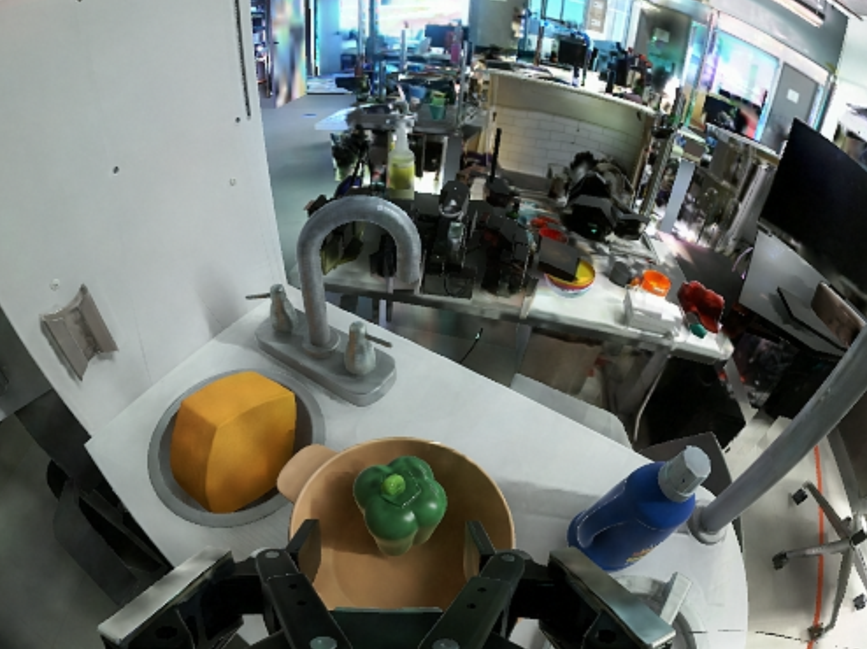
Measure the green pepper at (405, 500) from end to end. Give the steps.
Actual size ≈ 4.3 cm
Edges: (365, 521), (439, 484)
Apparent size = sqrt((439 - 365)^2 + (521 - 484)^2) = 83 px
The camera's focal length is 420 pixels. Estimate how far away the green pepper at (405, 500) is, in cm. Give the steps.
Depth = focal length * actual size / apparent size = 420 * 4.3 / 83 = 21.8 cm
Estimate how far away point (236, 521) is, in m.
0.285
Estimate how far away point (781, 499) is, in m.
1.192
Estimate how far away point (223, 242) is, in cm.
38.3
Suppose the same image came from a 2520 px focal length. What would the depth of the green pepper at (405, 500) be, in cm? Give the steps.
Depth = focal length * actual size / apparent size = 2520 * 4.3 / 83 = 130.6 cm
